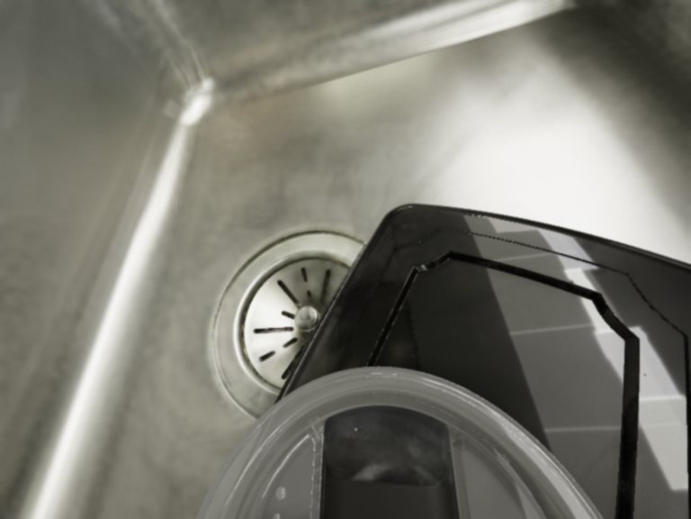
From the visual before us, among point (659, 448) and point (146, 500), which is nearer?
point (659, 448)

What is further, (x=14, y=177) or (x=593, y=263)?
(x=14, y=177)

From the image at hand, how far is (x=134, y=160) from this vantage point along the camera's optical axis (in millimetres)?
215

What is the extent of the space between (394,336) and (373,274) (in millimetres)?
24

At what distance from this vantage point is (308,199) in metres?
0.200

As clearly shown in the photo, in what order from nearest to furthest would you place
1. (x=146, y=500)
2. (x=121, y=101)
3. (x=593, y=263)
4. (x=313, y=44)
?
(x=593, y=263) < (x=146, y=500) < (x=121, y=101) < (x=313, y=44)

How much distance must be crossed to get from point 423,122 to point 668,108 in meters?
0.139

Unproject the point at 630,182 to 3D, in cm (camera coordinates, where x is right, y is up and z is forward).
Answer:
(15.4, 4.2, 14.8)

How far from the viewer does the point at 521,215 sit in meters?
0.155

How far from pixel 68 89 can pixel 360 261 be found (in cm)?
22.7

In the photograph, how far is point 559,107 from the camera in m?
0.180

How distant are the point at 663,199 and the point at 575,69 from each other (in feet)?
0.374

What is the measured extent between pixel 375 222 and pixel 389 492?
0.458 feet

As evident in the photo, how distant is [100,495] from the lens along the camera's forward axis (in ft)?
0.441

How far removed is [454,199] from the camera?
6.70 inches

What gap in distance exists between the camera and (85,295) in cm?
16.5

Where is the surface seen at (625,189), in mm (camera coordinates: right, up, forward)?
(151, 37, 147)

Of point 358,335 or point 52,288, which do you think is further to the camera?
point 52,288

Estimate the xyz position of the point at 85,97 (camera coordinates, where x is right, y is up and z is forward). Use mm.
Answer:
(-178, 110, 186)

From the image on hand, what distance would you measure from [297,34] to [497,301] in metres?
0.281

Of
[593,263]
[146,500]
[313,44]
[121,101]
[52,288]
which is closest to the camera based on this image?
[593,263]

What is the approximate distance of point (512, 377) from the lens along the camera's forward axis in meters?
0.079

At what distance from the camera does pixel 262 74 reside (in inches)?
10.52
